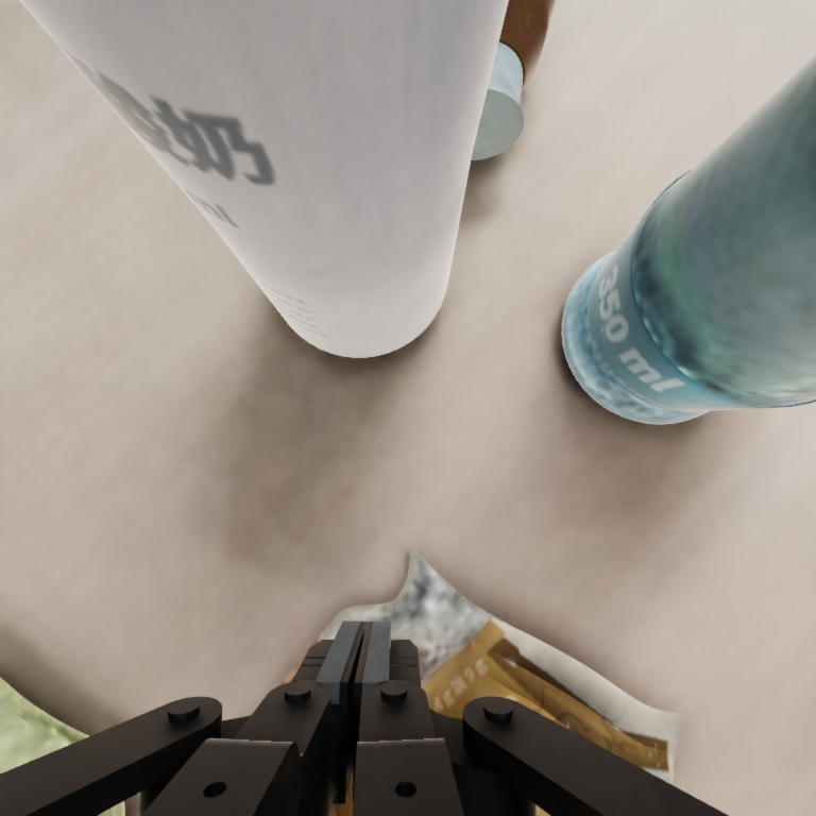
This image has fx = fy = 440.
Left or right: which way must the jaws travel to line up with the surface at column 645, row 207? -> right
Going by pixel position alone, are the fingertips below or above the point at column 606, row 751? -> above
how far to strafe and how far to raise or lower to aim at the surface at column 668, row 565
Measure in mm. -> right by 108; up by 16
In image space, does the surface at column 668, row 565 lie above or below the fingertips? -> above
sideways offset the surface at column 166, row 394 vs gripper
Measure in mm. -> left by 82
